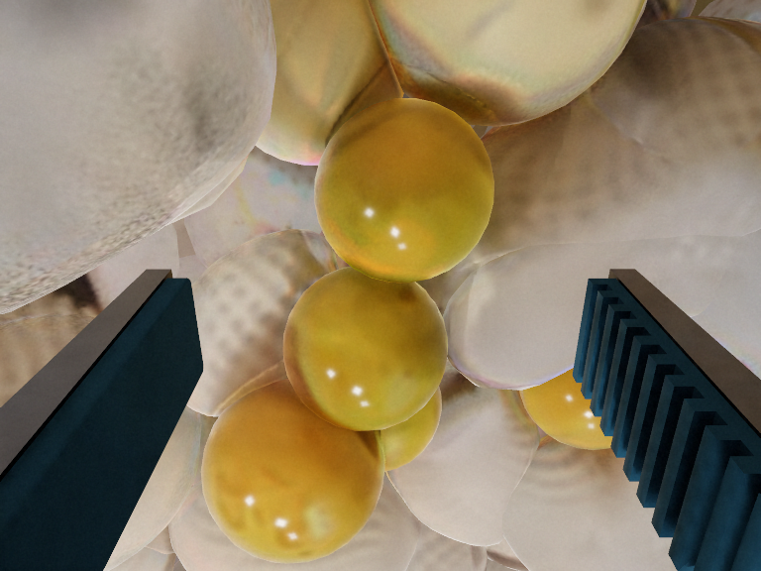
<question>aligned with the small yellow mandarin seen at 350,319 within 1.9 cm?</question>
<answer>No</answer>
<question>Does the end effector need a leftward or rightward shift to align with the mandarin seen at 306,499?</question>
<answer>Left</answer>
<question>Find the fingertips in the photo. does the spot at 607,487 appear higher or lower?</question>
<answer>Lower</answer>
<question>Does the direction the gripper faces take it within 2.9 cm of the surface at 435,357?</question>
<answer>No</answer>
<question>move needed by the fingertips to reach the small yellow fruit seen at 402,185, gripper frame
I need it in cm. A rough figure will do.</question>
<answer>0 cm to the right, 0 cm up, 6 cm forward</answer>
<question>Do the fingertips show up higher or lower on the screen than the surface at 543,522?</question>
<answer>Higher</answer>
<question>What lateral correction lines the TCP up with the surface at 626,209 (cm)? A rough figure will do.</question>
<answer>7 cm to the right</answer>
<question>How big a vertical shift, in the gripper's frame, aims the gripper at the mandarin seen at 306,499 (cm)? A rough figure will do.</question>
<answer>9 cm down</answer>
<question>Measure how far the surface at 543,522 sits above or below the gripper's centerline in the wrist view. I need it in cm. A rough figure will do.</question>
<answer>14 cm down</answer>
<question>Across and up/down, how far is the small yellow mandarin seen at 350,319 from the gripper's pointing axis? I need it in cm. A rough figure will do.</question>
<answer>1 cm to the left, 3 cm down</answer>
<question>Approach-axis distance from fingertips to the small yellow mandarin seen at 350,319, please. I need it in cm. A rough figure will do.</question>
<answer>6 cm</answer>
